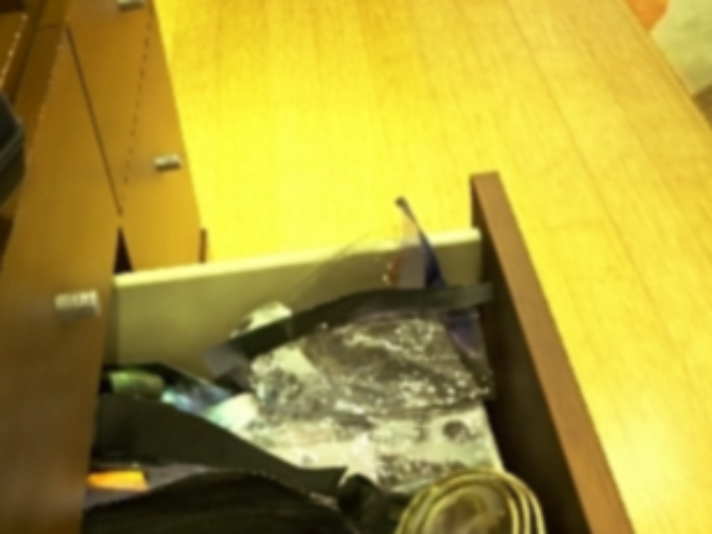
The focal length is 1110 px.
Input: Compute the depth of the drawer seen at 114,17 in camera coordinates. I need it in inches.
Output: 29.0
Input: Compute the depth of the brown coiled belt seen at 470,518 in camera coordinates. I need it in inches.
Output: 20.9
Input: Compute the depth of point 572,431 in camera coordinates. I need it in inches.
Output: 18.8
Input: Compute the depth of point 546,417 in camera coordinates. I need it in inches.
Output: 19.6
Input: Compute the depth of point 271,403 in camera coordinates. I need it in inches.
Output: 23.7
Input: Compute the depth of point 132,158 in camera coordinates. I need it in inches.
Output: 29.0
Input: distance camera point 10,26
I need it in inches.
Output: 22.0
